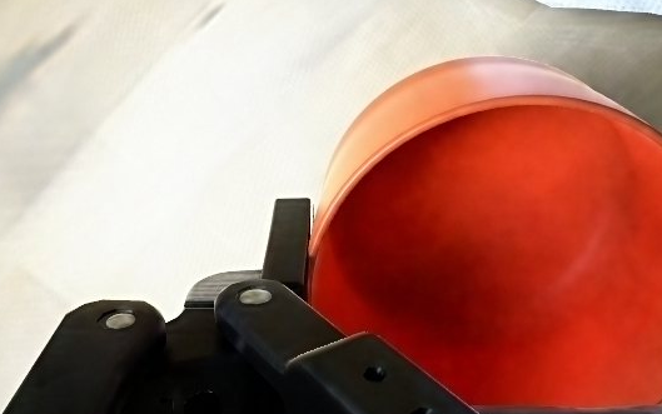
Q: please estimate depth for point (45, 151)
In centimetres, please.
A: ~24.2 cm
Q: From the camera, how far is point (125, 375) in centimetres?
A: ~10.3 cm
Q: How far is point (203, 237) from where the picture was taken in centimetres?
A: ~25.2 cm
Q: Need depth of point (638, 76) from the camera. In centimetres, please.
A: ~23.2 cm
